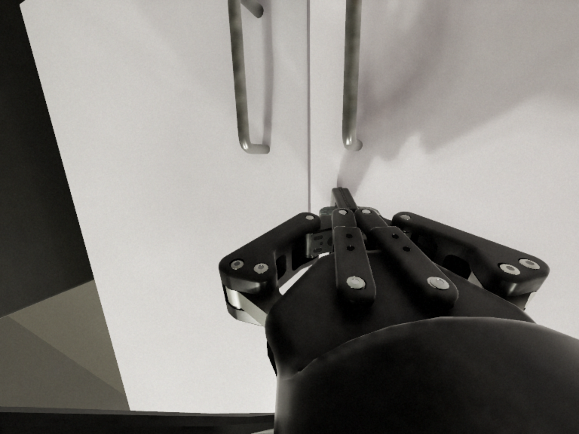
In the pointing direction, the distance still to close between the jaws and pixel x=212, y=279 is 1.5 inches.
The lateral shift required before the jaws line up with pixel x=212, y=279 is 5.0 inches to the left.
Your fingertips get to pixel x=212, y=221 if you move the hand 4.6 inches to the left, 1.9 inches down and 2.0 inches forward.
To face pixel x=160, y=302 head-on, the hand should translate 8.6 inches to the left and 7.4 inches down.
From the wrist cam's viewpoint, getting the tool on pixel x=212, y=279 means going down.
Along the camera's viewing axis, pixel x=160, y=302 is 12.7 inches out.
